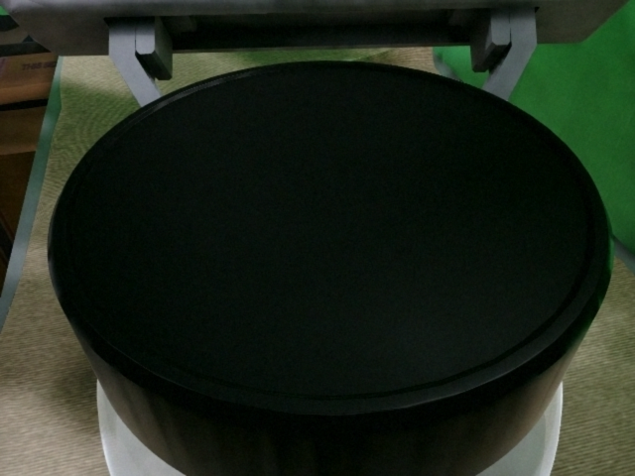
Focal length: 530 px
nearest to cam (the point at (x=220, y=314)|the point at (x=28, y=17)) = point at (x=220, y=314)
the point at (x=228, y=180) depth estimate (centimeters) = 9.9
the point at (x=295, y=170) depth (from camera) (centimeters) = 10.1
